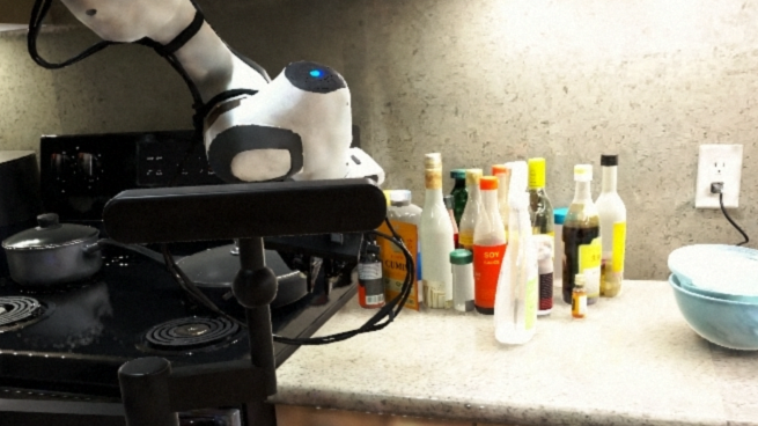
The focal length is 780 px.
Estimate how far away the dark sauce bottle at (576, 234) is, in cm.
136.5
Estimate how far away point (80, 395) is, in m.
1.224
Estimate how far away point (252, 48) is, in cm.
168.0
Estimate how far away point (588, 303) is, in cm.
142.6
